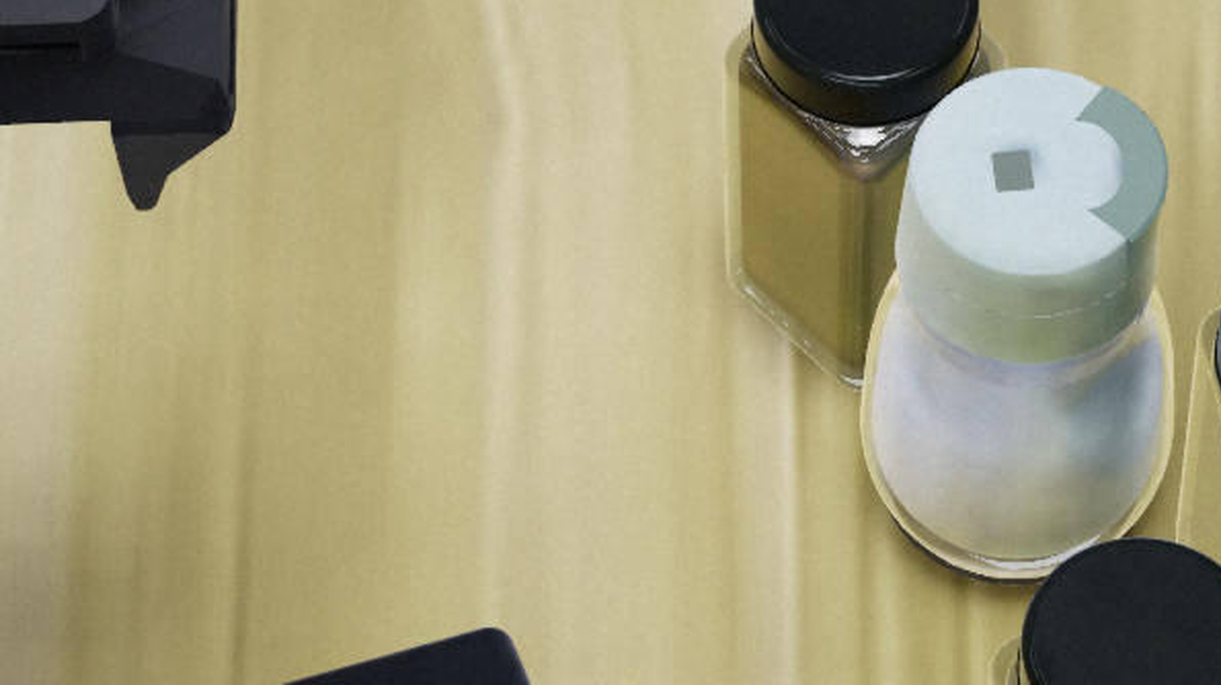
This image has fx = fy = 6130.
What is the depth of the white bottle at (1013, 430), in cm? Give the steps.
Real size ≈ 6.0 cm
Edge pixels: (859, 421), (1171, 441)
Size in the image = √((1171 − 859)² + (441 − 421)²) = 313 px
Distance = focal length × real size / size in the image = 6130 × 6.0 / 313 = 117.5 cm
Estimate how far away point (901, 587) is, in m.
1.21
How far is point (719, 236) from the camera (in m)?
1.25
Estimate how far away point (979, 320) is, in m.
1.12
